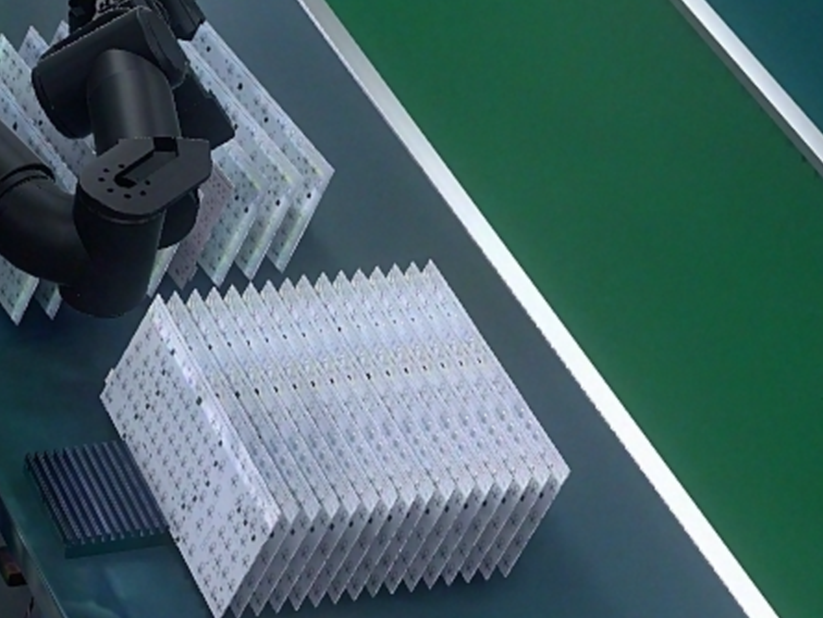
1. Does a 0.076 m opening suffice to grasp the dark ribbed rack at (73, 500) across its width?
No.
